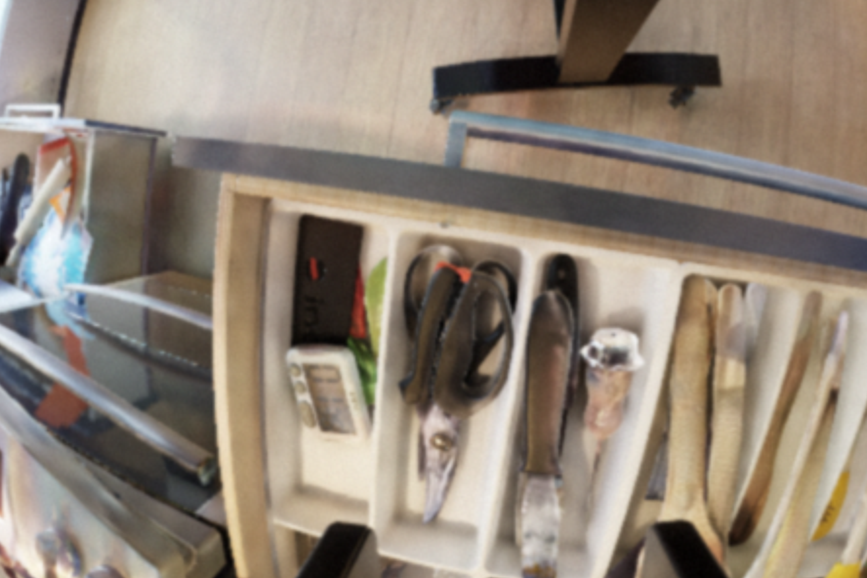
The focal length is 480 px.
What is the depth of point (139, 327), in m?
0.72
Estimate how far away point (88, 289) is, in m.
0.70
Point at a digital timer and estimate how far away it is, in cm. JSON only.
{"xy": [336, 371], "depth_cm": 33.7}
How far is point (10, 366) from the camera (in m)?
0.42
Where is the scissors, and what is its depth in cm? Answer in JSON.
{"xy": [452, 393], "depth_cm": 33.1}
